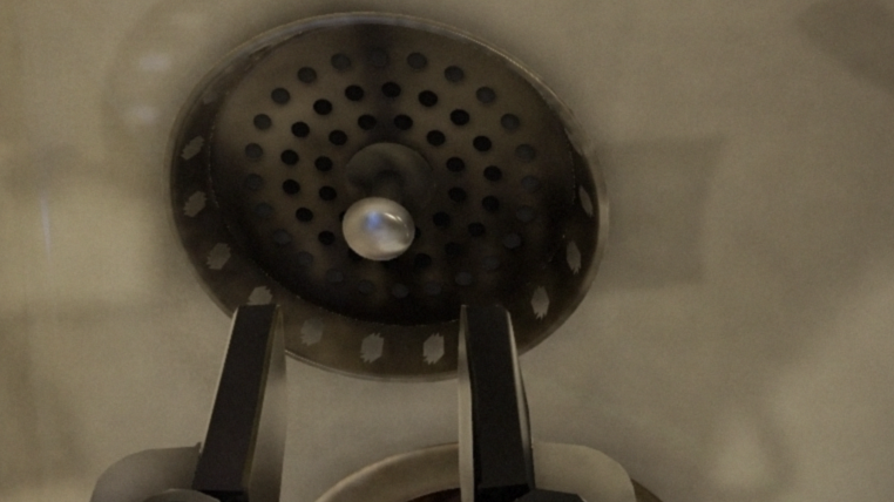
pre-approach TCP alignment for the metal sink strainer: right by 0.002 m; up by 0.008 m
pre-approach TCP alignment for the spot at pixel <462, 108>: right by 0.015 m; up by 0.018 m
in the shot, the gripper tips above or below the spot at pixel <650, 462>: above
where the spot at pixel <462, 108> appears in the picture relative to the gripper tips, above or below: above
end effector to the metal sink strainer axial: 0.051 m
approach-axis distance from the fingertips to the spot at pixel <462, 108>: 0.049 m
